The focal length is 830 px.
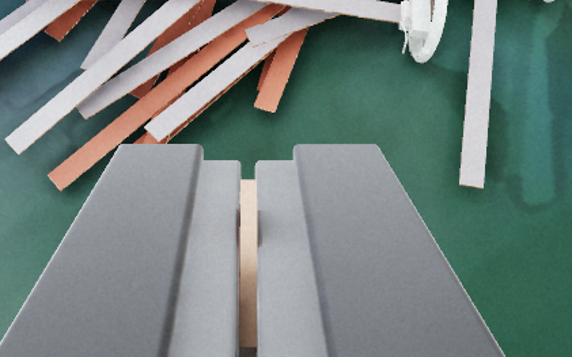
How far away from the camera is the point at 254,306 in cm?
4.8

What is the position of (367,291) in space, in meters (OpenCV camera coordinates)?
(0.004, 0.006, 0.042)

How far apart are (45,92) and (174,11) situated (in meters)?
0.078

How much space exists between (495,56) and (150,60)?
171 mm

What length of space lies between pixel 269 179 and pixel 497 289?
1.064ft

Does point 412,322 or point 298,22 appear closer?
point 412,322

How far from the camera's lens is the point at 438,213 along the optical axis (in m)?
0.381

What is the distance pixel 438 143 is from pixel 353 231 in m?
0.353

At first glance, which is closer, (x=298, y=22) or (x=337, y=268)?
(x=337, y=268)

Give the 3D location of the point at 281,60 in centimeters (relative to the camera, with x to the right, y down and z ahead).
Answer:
(-0.2, -5.7, 40.0)

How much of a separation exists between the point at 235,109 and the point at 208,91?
0.023 m

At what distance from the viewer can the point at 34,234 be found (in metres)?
0.369

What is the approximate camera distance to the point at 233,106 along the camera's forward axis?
1.312 ft

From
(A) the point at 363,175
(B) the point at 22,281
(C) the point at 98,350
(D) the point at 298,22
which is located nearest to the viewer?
(C) the point at 98,350

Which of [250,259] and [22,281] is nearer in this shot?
[250,259]

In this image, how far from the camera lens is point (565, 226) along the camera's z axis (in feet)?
1.248

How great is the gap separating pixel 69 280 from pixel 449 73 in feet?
1.262

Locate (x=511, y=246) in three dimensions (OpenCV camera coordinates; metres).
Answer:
(0.099, 0.030, 0.375)

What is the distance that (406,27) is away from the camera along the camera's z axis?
39.3 centimetres

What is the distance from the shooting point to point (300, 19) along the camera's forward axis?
1.298ft

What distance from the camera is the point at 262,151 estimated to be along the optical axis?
0.390m

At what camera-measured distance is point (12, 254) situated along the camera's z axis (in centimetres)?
36.4

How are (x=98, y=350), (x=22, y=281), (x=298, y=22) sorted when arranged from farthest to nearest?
(x=298, y=22)
(x=22, y=281)
(x=98, y=350)
